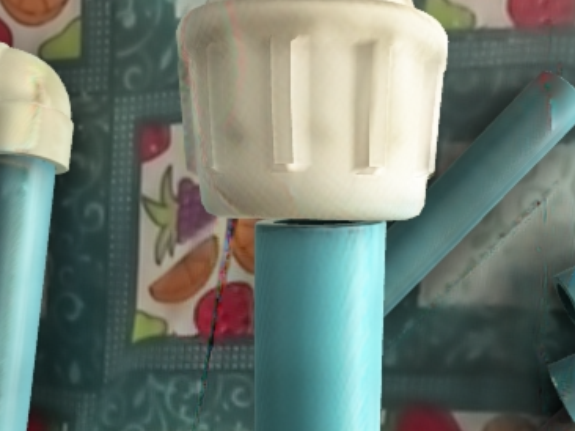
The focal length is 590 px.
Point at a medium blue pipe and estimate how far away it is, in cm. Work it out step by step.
Position in the image: (428, 244)
Opposite edges: (446, 170), (488, 211)
Apparent size = sqrt((488 - 446)^2 + (211 - 170)^2) = 59 px
Real size: about 2.0 cm
Depth = focal length * real size / apparent size = 590 * 2.0 / 59 = 20.0 cm
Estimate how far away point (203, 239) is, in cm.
23.4
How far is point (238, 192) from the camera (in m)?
0.081
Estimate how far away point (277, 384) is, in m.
0.090
